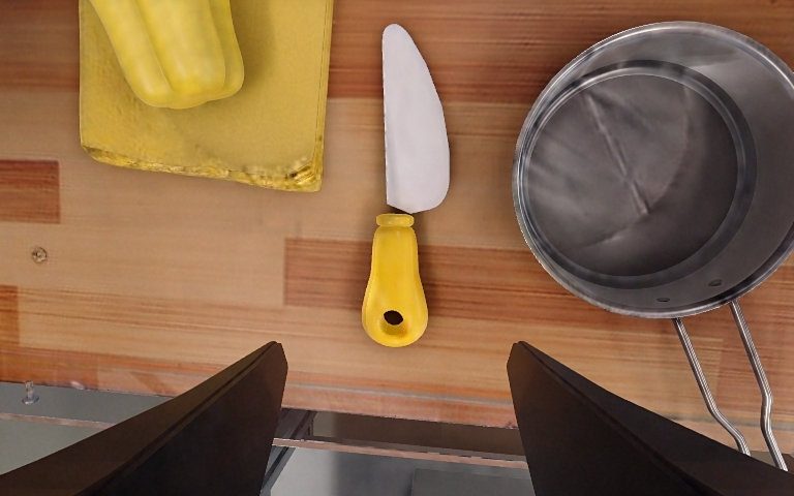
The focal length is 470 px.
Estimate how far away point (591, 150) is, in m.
0.188
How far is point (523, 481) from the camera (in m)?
0.545
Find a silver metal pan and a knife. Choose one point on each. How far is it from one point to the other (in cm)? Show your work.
Silver metal pan: at (668, 184), depth ≈ 18.6 cm
Knife: at (421, 167), depth ≈ 19.0 cm
Difference in the image plane ≈ 9.8 cm
Depth difference = 19.0 − 18.6 = 0.4 cm
Total distance = √(difference in the image plane² + depth difference²) = √(9.8² + 0.4²) = 9.8 cm
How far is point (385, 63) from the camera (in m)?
0.189
